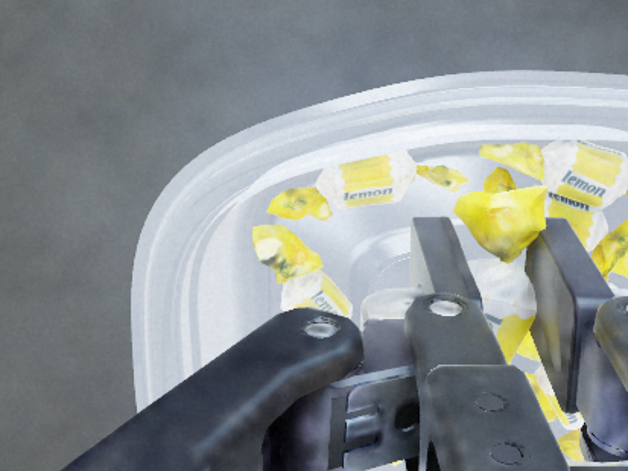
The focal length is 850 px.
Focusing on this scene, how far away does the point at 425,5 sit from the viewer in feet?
0.752

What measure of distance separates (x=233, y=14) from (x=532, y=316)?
12.1 cm

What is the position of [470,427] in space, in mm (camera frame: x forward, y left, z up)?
(90, -17, -20)

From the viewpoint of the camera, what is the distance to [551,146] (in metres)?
0.236

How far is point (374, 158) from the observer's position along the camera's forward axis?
0.232m

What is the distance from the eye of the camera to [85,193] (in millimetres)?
252

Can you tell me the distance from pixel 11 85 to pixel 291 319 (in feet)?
0.509

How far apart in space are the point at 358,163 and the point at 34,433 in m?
0.148

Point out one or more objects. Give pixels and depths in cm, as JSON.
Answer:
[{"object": "sweet", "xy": [294, 271], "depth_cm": 25.0}]

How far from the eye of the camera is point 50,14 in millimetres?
232

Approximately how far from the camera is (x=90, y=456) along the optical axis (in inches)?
3.65

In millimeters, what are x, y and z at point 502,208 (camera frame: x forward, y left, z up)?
(158, -35, 5)

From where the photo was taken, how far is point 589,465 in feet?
0.319

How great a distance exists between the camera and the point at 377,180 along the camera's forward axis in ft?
0.757

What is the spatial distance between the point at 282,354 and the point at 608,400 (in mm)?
51
